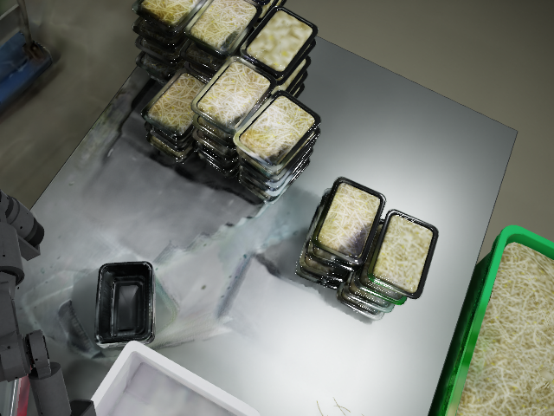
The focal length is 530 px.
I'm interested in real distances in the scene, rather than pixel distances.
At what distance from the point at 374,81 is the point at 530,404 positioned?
3.225ft

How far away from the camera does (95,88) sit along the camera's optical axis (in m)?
2.37

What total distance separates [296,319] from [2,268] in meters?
0.71

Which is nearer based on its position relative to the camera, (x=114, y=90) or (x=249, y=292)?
(x=249, y=292)

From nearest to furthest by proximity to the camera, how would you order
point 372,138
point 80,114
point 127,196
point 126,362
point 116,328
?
point 126,362 → point 116,328 → point 127,196 → point 372,138 → point 80,114

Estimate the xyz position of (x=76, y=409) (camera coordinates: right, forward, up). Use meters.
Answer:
(-0.332, 0.880, -0.334)

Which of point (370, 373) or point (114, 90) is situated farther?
point (114, 90)

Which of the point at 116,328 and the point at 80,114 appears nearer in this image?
the point at 116,328

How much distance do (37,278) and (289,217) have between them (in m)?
0.64

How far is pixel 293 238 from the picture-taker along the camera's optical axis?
4.613 ft

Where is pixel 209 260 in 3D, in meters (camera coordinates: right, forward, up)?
(-0.171, 1.352, -0.133)

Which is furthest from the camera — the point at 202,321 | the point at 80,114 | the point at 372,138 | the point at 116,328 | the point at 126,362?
the point at 80,114

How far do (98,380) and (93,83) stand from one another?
5.121ft

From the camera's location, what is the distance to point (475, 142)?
1.61 metres

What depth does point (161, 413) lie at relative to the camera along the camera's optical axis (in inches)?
46.52

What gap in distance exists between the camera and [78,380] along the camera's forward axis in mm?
1203

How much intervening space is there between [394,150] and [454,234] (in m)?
0.29

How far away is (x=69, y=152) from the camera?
2236 mm

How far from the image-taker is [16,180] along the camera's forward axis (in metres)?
2.16

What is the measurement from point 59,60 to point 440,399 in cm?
209.7

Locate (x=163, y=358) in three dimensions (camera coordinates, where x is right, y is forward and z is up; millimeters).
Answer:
(-226, 1056, -299)

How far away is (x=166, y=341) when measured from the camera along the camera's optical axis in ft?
4.14

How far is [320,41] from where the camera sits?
1671 mm
